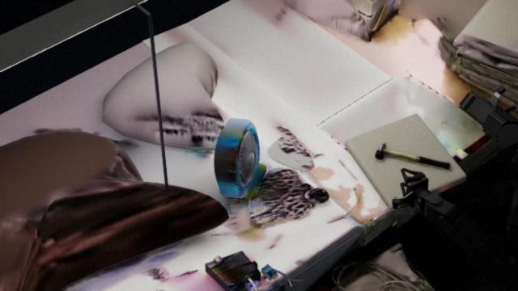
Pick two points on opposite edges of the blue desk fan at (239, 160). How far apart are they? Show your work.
Actual size ≈ 28.4 cm
Edges: (239, 119), (239, 199)
Apparent size = 199 - 119 = 80 px
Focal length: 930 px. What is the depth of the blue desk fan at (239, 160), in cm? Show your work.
Distance from the camera = focal length * actual size / apparent size = 930 * 28.4 / 80 = 330.1 cm
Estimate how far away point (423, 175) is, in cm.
301.2
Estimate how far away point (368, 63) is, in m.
3.86
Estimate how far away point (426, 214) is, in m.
2.97
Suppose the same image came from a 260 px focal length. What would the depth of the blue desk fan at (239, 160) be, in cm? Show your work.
Distance from the camera = focal length * actual size / apparent size = 260 * 28.4 / 80 = 92.3 cm
